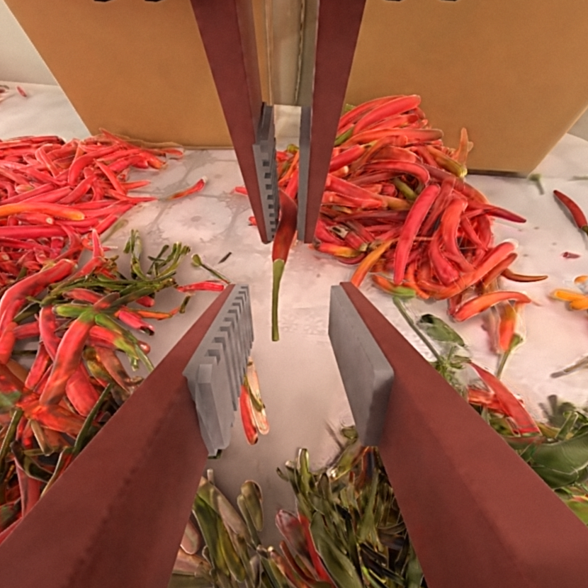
[INFO] depth reading for the chili at x=467, y=312: 178 mm.
[INFO] distance camera to the green stems at x=225, y=567: 97 mm.
[INFO] nearest to cam (point x=202, y=73|point x=480, y=389): Point x=480, y=389.
